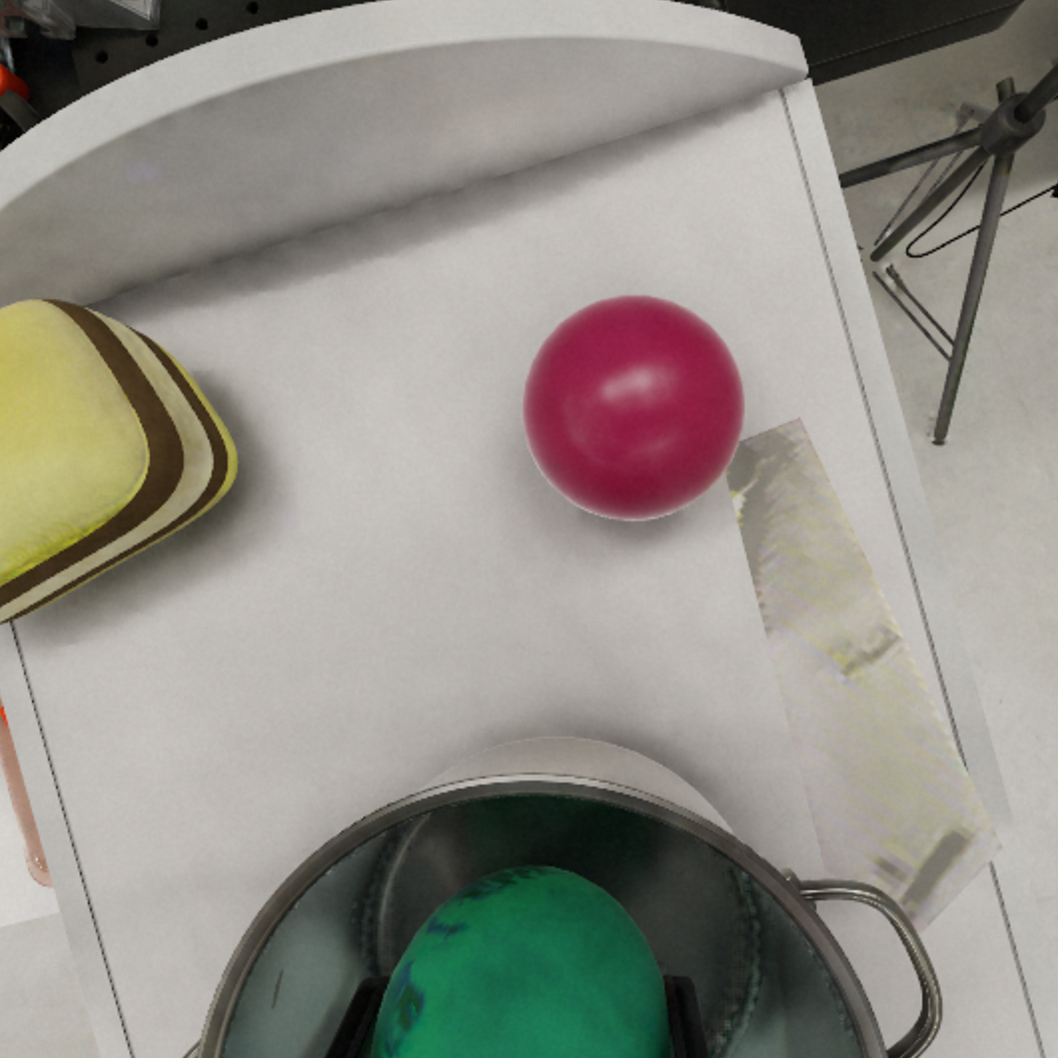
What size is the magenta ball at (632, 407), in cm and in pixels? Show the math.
Physical size ≈ 4.6 cm
Endpoints: (632, 295), (632, 521)
Size in pixels = 521 − 295 = 226 px
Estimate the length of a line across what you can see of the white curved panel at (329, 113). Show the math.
Physical size ≈ 5.0 cm
Endpoints: (299, 16), (361, 217)
Size in pixels = √((361 − 299)² + (217 − 16)²) = 210 px
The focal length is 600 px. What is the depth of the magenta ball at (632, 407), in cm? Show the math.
Depth = focal length × physical size / size in pixels = 600 × 4.6 / 226 = 12.2 cm
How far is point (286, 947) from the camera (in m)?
0.118
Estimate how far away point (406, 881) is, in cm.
15.7
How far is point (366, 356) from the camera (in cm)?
16.4
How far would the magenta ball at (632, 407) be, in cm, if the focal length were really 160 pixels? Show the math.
Depth = focal length × physical size / size in pixels = 160 × 4.6 / 226 = 3.3 cm
